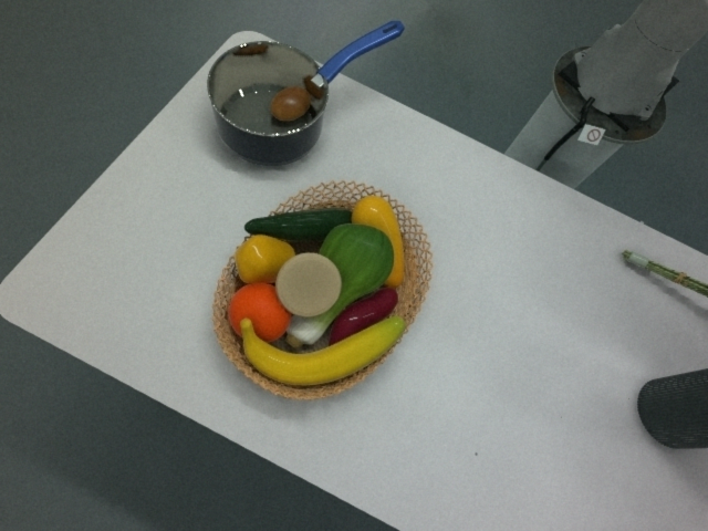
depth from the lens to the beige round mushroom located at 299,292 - 547mm
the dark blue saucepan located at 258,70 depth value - 719mm
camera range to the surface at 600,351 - 670mm
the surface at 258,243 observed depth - 546mm
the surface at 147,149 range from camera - 678mm
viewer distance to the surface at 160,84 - 1632mm
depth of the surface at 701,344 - 701mm
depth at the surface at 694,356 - 691mm
